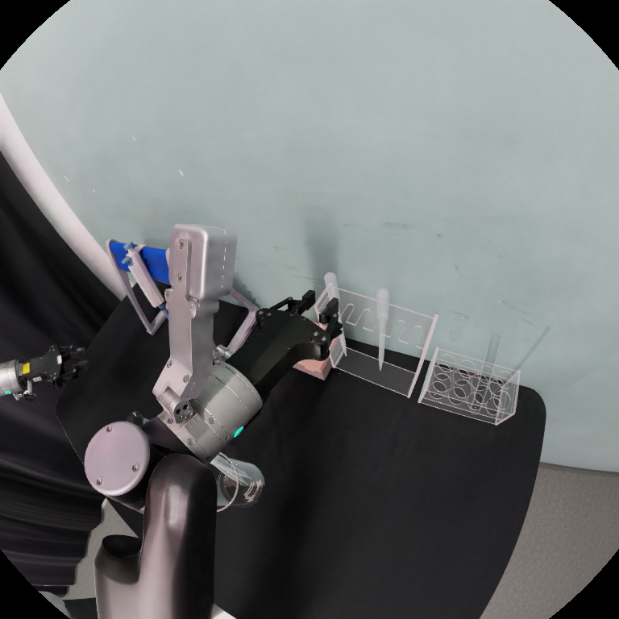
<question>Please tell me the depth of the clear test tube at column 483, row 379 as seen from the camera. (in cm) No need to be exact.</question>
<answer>Approx. 32 cm.</answer>
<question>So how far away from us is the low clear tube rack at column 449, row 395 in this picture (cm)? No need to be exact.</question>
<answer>Approx. 35 cm.</answer>
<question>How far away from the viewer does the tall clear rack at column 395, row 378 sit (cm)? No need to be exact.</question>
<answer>Approx. 45 cm.</answer>
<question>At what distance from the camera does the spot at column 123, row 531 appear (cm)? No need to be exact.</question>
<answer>Approx. 88 cm.</answer>
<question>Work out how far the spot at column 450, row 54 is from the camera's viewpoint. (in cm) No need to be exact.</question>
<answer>Approx. 11 cm.</answer>
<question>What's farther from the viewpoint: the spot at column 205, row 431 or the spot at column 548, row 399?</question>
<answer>The spot at column 548, row 399.</answer>
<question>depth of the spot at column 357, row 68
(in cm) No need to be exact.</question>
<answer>Approx. 15 cm.</answer>
